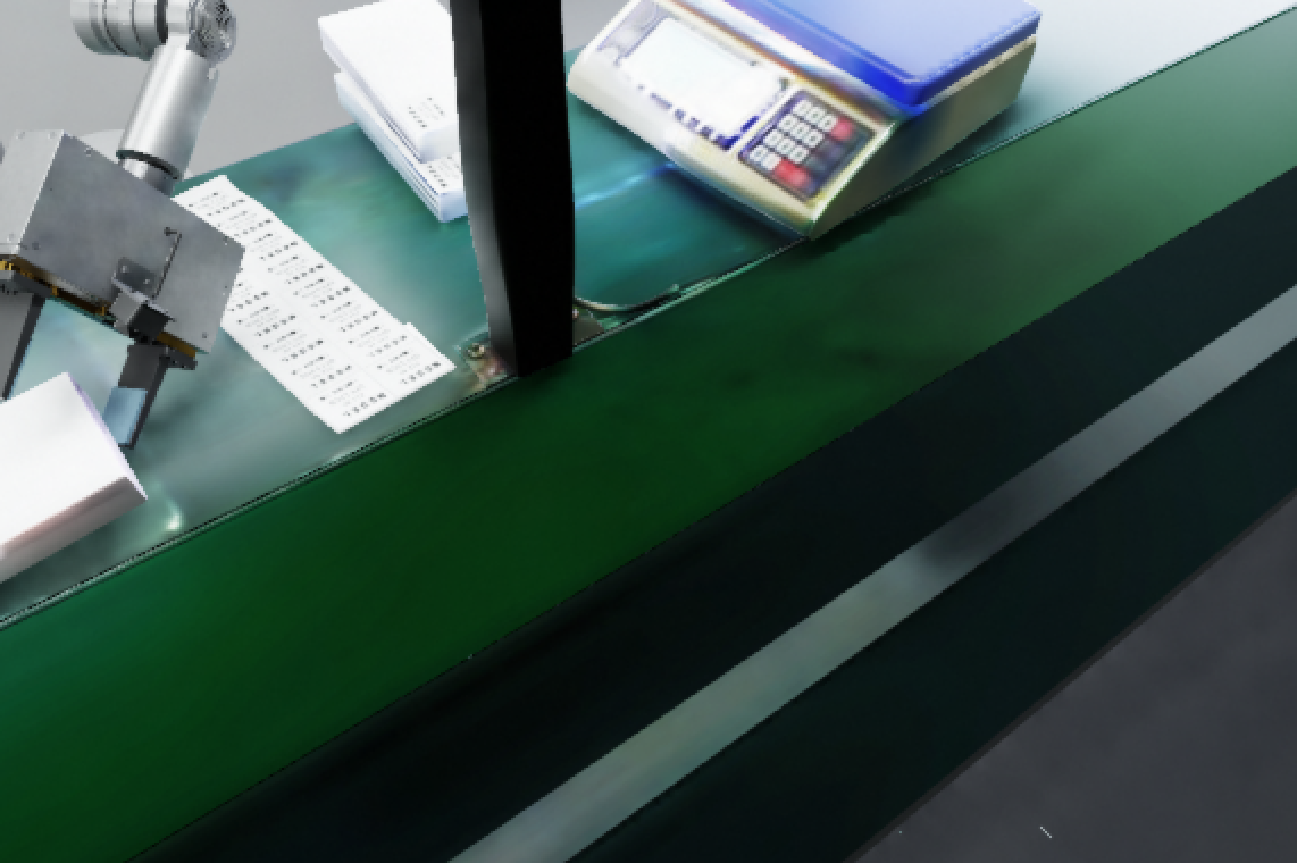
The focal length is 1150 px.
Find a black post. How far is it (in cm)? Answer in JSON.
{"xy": [509, 14], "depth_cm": 63.4}
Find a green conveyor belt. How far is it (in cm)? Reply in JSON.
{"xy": [212, 639], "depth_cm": 70.8}
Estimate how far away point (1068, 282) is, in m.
0.995
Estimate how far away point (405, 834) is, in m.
0.645
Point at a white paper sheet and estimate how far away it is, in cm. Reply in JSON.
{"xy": [316, 305], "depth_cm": 88.7}
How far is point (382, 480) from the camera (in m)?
0.795
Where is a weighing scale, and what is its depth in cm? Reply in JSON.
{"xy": [837, 135], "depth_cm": 97.9}
